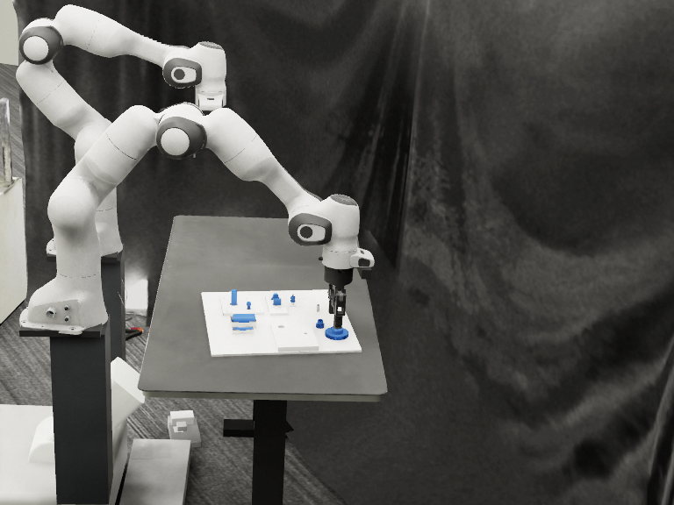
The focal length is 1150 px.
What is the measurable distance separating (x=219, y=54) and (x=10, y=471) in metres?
1.33

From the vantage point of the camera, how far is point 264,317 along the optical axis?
3.10 meters

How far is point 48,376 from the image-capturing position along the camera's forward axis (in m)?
4.28

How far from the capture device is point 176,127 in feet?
8.93

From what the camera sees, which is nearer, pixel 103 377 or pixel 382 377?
pixel 382 377

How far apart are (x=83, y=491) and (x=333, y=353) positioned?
81.3 cm

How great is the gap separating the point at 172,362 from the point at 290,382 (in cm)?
30.5

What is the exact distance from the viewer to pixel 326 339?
2995 mm

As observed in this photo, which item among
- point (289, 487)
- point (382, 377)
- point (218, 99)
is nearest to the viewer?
point (382, 377)

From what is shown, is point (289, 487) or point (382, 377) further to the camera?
point (289, 487)

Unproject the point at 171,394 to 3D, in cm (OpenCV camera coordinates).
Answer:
(-39.1, 33.5, 272.5)

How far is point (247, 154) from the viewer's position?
9.165 ft

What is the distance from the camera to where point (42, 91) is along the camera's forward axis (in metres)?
3.23

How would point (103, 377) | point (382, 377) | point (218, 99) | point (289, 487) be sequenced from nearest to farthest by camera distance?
point (382, 377), point (103, 377), point (218, 99), point (289, 487)

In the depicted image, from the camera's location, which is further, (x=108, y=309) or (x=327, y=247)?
(x=108, y=309)

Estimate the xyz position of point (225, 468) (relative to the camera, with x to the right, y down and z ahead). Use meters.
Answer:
(-0.366, 0.708, 3.770)

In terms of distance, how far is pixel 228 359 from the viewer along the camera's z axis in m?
2.87

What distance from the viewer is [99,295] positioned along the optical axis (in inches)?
117.37

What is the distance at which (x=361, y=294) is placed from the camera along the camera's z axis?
3.29 meters

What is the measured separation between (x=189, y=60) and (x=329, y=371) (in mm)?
1015

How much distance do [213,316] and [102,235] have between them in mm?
523

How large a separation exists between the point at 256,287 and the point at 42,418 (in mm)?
840

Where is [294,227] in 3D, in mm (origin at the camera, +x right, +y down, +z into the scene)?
(-106, -62, 2868)
